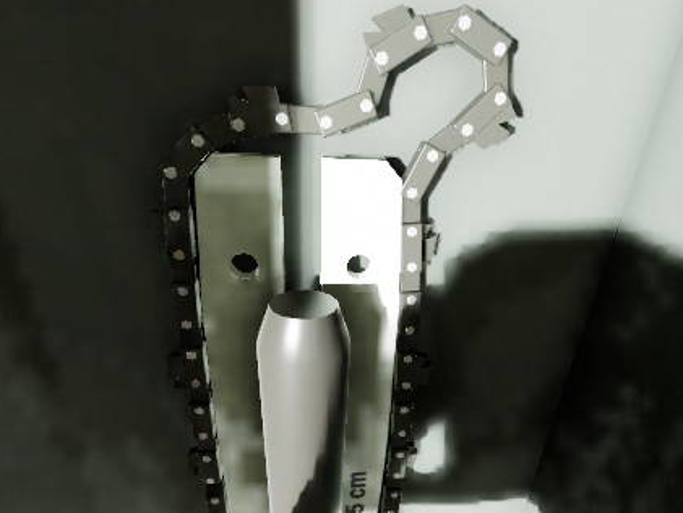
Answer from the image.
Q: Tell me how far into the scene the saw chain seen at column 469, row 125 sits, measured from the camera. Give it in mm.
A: 74
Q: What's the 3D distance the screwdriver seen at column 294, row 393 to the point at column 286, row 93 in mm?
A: 47
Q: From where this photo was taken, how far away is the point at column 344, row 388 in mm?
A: 75
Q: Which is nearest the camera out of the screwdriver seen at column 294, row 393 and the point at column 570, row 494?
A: screwdriver seen at column 294, row 393
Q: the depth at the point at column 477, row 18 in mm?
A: 70
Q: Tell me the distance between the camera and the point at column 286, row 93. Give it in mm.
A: 75
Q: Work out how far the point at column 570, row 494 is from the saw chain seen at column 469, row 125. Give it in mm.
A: 83
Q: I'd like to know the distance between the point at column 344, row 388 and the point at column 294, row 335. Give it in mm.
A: 15
